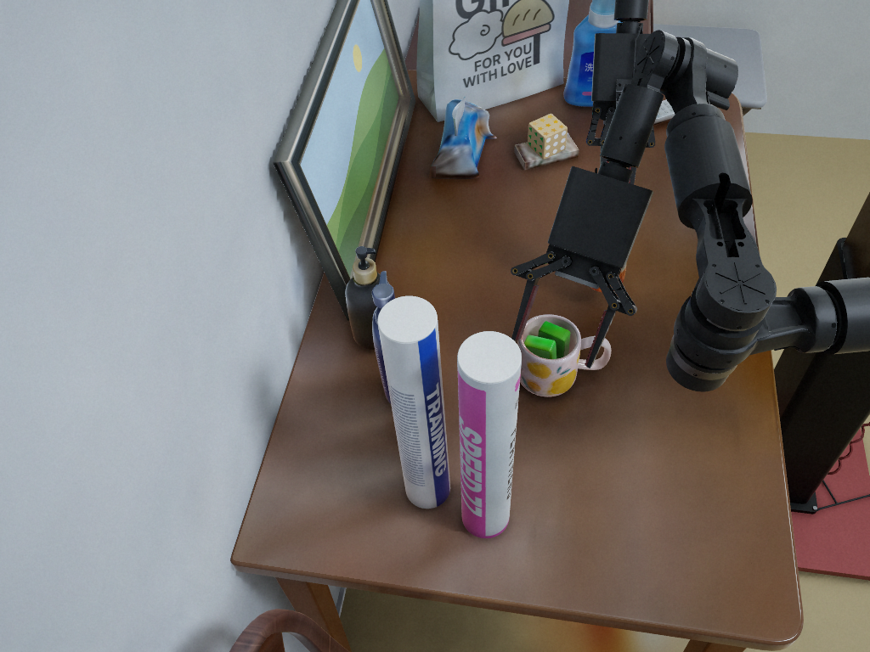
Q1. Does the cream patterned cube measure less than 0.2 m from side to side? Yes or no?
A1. Yes

